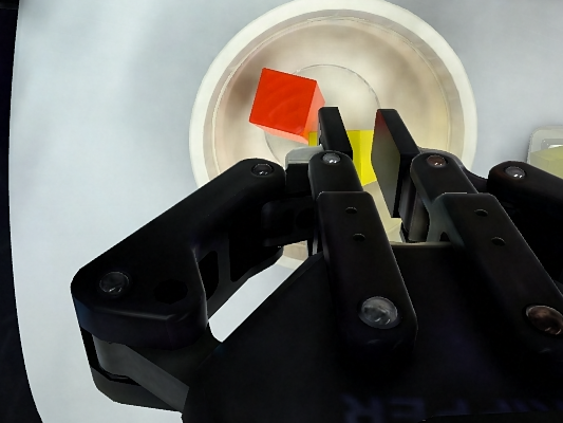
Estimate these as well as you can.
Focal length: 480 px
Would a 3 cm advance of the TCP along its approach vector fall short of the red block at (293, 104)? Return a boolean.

true

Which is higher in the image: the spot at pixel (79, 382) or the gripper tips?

the gripper tips

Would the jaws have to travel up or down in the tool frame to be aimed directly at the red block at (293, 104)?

down

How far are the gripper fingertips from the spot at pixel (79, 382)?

32.4 cm

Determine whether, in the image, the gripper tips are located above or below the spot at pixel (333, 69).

below

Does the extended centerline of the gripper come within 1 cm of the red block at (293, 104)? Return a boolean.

false

